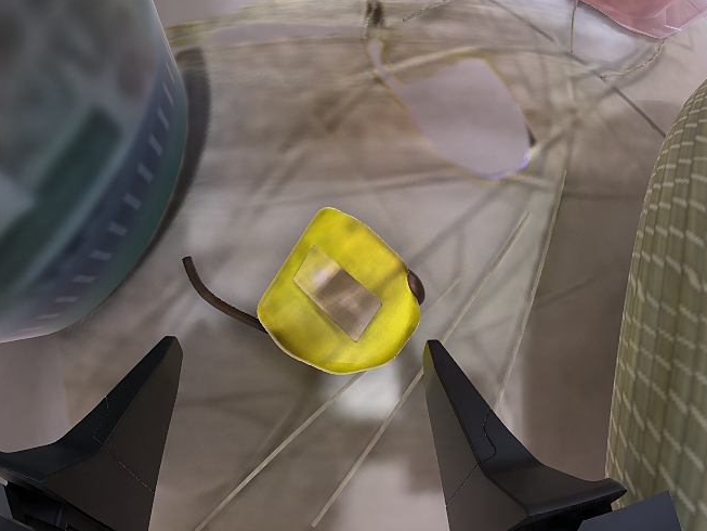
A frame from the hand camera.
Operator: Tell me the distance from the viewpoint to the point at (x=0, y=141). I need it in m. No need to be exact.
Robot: 0.06
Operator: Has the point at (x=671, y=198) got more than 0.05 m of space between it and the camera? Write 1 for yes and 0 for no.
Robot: 1
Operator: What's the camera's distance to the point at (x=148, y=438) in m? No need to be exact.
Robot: 0.10
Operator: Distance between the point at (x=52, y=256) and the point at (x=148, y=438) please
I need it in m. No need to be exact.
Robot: 0.07
